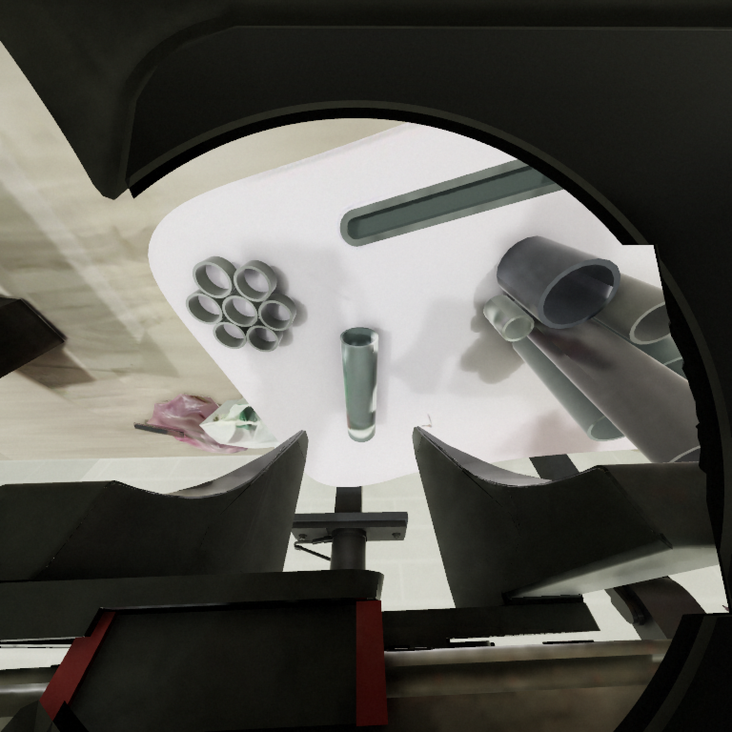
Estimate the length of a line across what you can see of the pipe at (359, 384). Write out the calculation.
Actual size ≈ 3.0 cm
Edges: (344, 384), (377, 384)
Size in pixels = 377 − 344 = 33 px
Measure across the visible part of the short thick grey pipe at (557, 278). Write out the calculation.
Actual size ≈ 4.6 cm
Edges: (541, 323), (569, 246)
Size in pixels = √((569 − 541)² + (323 − 246)²) = 82 px
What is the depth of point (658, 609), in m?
0.333
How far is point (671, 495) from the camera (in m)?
0.033
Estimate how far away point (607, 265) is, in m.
0.126
